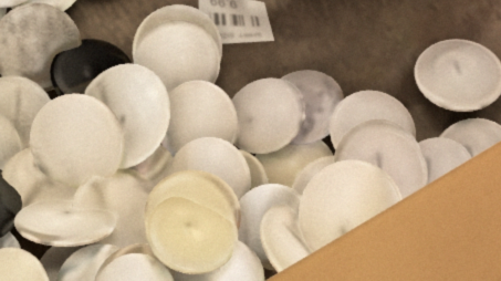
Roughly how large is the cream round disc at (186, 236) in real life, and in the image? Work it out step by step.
Physical size ≈ 4.2 cm
Edges: (147, 219), (231, 256)
Size in the image = √((231 − 147)² + (256 − 219)²) = 92 px
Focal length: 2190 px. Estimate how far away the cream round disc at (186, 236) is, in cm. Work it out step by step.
Depth = focal length × physical size ÷ size in the image = 2190 × 4.2 ÷ 92 = 100.0 cm
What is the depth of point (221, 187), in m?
1.007
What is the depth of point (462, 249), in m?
0.809
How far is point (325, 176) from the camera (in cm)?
100.1
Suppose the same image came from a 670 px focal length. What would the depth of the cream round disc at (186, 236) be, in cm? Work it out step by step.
Depth = focal length × physical size ÷ size in the image = 670 × 4.2 ÷ 92 = 30.6 cm
